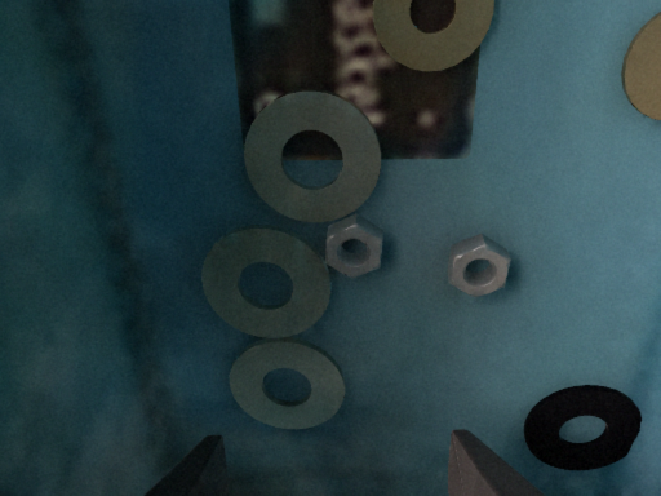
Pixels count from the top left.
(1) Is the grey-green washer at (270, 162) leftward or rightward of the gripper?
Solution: Pretty sure it's left.
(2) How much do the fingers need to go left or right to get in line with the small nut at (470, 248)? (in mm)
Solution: From here, 23 millimeters to the right.
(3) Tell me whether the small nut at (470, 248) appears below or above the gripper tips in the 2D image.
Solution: The small nut at (470, 248) appears above the gripper tips in the 2D image.
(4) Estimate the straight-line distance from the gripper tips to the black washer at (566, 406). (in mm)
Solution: Looks like 50 millimeters.
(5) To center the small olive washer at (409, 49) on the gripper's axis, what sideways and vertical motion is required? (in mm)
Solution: It's 11 millimeters to the right and 73 millimeters up.
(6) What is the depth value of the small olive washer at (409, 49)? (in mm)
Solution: It's roughly 82 millimeters from the lens.
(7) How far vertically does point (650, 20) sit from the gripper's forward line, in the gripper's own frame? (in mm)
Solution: Point (650, 20) is 77 millimeters up.
